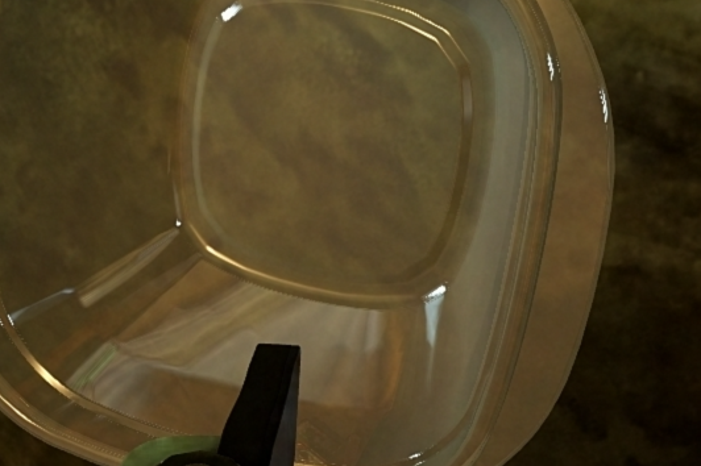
Input: Which way is the clear plastic bowl seen at [322, 46] from the fingertips, left or right, and how far? I need it in cm.
Output: left 5
Input: How far ahead of your fingertips is the clear plastic bowl seen at [322, 46], counting only the way the gripper faces? I need it in cm. Digits only.
Output: 15
